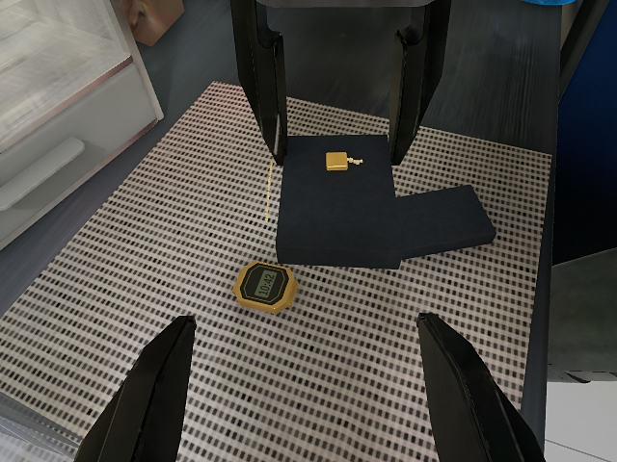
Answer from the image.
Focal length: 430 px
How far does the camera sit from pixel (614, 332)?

0.317 metres

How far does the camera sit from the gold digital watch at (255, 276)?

0.279 metres

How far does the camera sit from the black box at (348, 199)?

0.172 metres

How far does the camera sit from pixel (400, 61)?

0.159 metres

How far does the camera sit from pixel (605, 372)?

0.356 metres

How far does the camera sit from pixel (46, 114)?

0.298 metres

